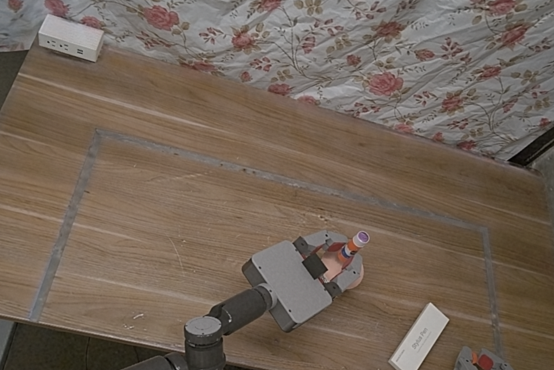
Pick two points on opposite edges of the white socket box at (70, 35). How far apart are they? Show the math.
Physical span ~ 8.4 cm
Opposite edges: (65, 54), (75, 22)
Apparent span = sqrt((75 - 65)**2 + (54 - 22)**2) = 34 px
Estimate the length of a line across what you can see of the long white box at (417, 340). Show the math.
Physical span ~ 6.3 cm
Opposite edges: (407, 333), (430, 349)
Apparent span = sqrt((430 - 407)**2 + (349 - 333)**2) = 28 px
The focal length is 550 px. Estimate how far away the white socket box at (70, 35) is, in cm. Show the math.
Depth = focal length * physical span / apparent span = 550 * 8.4 / 34 = 135.9 cm
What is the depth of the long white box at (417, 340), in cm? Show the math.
Depth = focal length * physical span / apparent span = 550 * 6.3 / 28 = 123.8 cm
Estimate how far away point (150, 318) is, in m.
1.119
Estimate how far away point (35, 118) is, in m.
1.258
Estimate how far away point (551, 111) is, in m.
1.475
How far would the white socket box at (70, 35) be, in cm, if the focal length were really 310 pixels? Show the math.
Depth = focal length * physical span / apparent span = 310 * 8.4 / 34 = 76.6 cm
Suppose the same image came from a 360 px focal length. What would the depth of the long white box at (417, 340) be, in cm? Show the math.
Depth = focal length * physical span / apparent span = 360 * 6.3 / 28 = 81.0 cm
